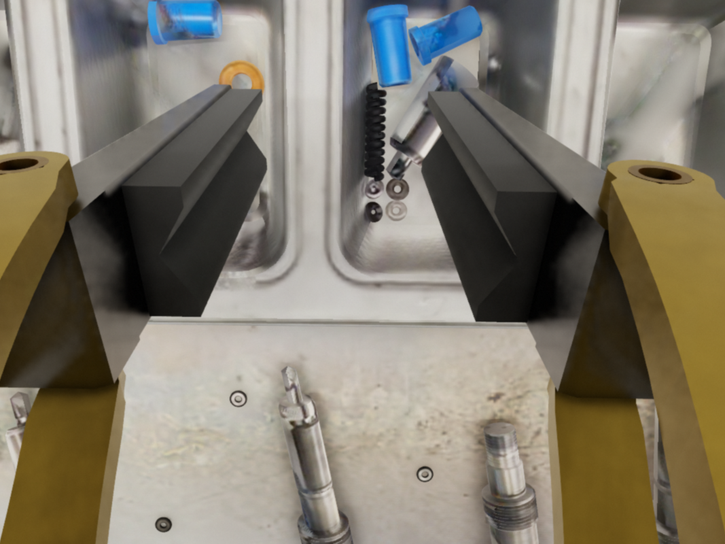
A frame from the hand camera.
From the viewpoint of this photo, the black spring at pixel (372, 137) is 18 centimeters away.
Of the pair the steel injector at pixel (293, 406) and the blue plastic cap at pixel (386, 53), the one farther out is the steel injector.
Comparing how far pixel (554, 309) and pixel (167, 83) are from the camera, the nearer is pixel (554, 309).
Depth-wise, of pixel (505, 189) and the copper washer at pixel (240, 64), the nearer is pixel (505, 189).
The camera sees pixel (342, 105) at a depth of 15 centimeters.
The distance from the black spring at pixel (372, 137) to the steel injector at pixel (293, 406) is 11 centimeters.
